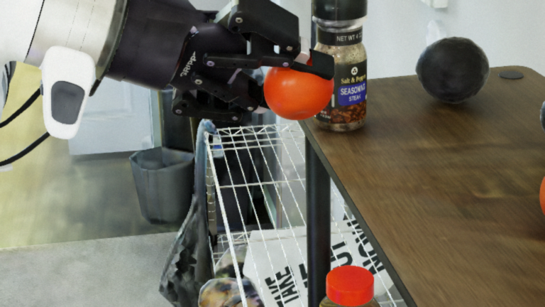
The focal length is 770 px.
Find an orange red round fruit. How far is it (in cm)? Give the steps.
Pixel: (287, 94)
Endpoints: (263, 87), (328, 102)
Span in the image = √((328 - 263)² + (102 - 87)²) = 67 px
True span ≈ 5.5 cm
Depth = focal length × true span / span in the image = 770 × 5.5 / 67 = 63.2 cm
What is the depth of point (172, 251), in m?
2.056
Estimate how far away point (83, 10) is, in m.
0.525
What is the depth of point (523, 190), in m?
0.635
